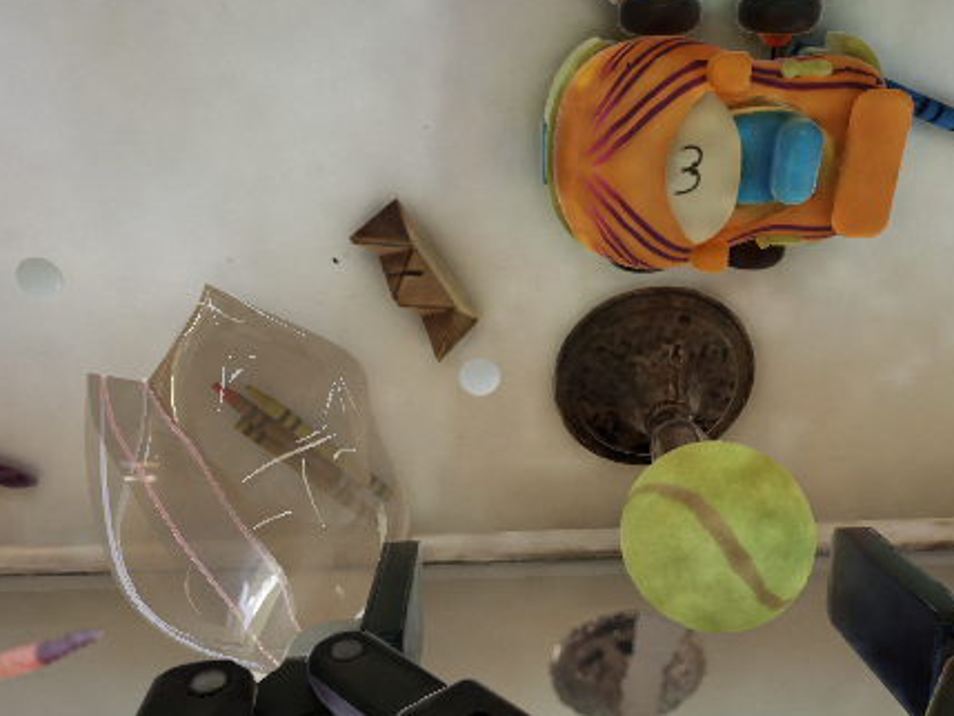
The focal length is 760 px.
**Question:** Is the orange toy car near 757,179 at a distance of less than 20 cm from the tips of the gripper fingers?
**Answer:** Yes.

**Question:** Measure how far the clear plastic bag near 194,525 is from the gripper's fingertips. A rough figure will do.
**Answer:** 16 cm.

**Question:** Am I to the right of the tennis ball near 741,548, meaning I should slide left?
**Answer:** No.

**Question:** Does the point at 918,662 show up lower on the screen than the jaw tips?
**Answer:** Yes.

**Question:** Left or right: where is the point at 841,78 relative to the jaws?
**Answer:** Right.

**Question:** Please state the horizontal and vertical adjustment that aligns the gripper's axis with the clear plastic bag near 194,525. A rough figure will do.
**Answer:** Left 13 cm, down 3 cm.

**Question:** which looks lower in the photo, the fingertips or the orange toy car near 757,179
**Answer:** The fingertips.

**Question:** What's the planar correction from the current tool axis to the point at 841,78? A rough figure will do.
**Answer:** Right 9 cm, up 11 cm.

